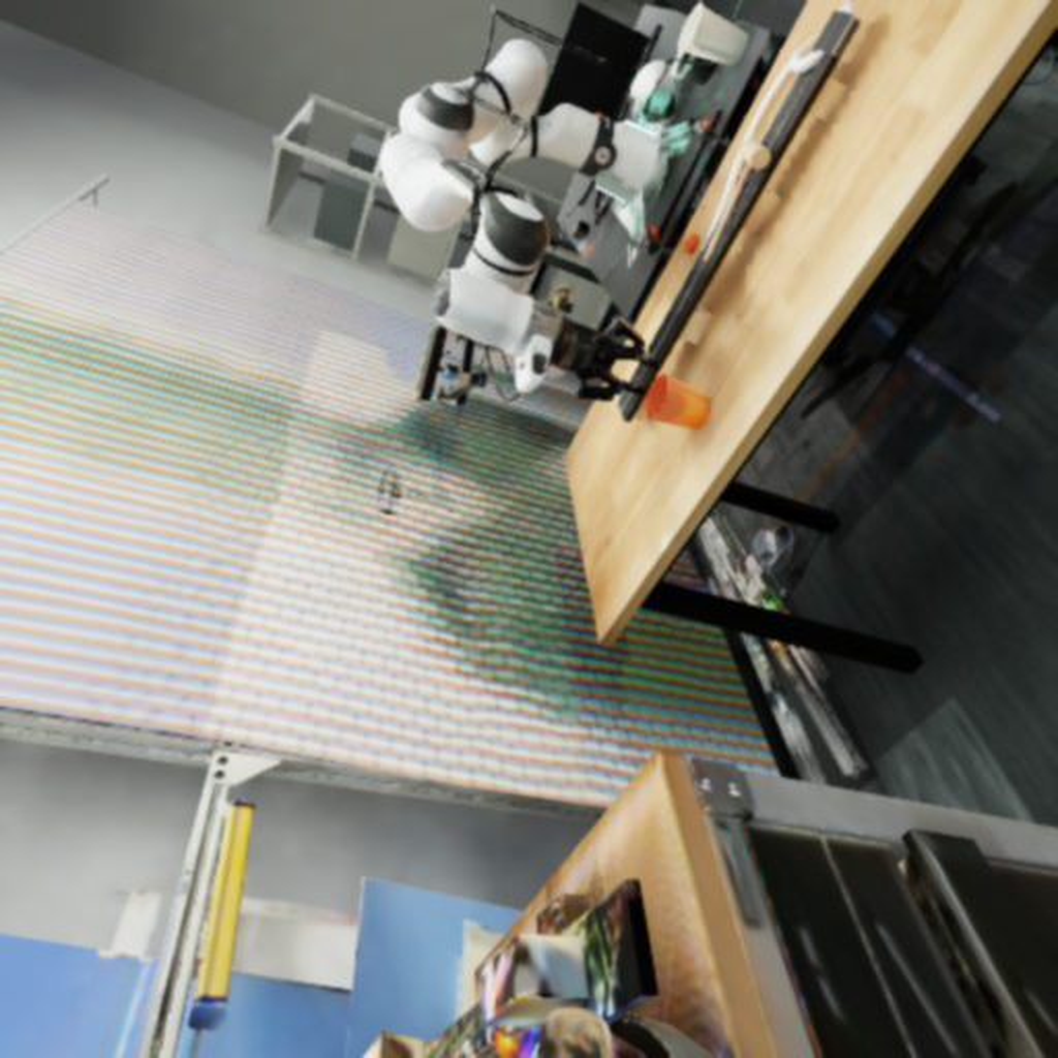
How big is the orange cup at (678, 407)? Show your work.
True span ≈ 10.9 cm
Endpoints: (648, 392), (706, 421)
Apparent span = √((706 − 648)² + (421 − 392)²) = 65 px
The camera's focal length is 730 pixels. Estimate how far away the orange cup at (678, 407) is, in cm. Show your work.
Depth = focal length × true span / apparent span = 730 × 10.9 / 65 = 122.4 cm
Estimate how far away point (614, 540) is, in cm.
140.8
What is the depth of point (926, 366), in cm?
175.6
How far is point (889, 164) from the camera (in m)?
0.920
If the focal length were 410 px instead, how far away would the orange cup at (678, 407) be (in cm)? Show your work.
Depth = focal length × true span / apparent span = 410 × 10.9 / 65 = 68.8 cm
